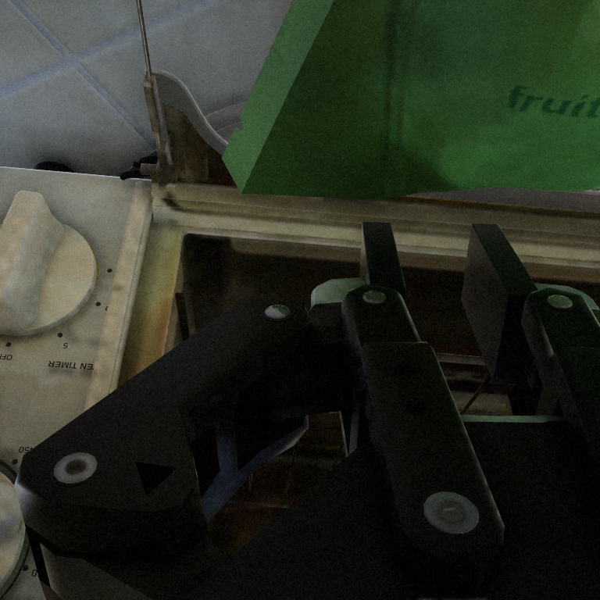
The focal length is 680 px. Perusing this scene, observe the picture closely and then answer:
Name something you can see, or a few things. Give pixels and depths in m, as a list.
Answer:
- oven rack (459, 357): 0.218 m

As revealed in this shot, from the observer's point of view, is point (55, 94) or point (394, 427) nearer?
point (394, 427)

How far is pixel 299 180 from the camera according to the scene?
16.2cm

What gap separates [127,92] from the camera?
0.221 m

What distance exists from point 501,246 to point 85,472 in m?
0.106

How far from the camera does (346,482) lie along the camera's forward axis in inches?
3.56

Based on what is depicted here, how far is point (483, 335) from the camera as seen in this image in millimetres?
154

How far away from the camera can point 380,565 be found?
7.6 centimetres

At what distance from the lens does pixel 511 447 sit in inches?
3.77

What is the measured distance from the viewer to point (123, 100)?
22.4cm

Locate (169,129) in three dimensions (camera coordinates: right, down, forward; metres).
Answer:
(-0.037, -0.048, 0.193)

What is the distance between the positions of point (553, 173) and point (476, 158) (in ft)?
0.060

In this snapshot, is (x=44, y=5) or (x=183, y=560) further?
(x=44, y=5)

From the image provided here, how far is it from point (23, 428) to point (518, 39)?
14.8 cm

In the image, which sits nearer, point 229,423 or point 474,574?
point 474,574

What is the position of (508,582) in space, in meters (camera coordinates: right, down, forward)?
(0.023, 0.031, 0.074)

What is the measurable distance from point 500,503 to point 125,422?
0.051 meters

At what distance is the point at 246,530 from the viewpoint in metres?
0.380
